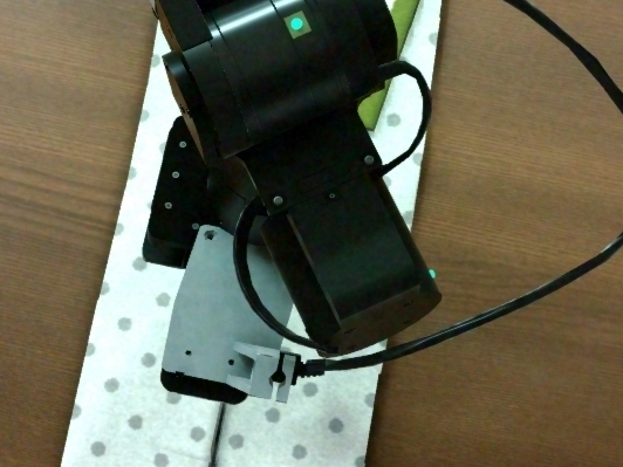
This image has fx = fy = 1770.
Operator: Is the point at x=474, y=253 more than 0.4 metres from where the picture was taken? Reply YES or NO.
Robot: YES
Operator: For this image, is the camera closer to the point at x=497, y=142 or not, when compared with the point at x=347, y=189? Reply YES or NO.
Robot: NO
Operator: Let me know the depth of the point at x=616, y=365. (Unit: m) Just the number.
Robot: 1.013
